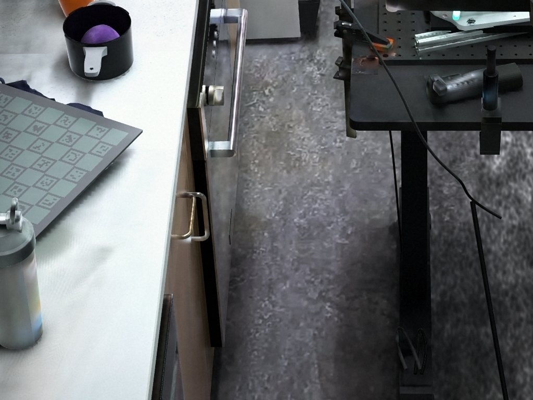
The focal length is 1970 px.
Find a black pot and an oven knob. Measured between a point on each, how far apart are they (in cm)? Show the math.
Black pot: pixel (115, 52), depth: about 322.9 cm
Oven knob: pixel (212, 95), depth: about 352.9 cm
Gap in the image plane: about 16.0 cm
Depth gap = 352.9 - 322.9 = 30.0 cm
Distance = sqrt(gap in the image plane^2 + depth gap^2) = sqrt(16.0^2 + 30.0^2) = 34.0 cm
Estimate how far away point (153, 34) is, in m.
3.357
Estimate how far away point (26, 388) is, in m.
2.730
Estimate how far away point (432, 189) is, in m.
4.365
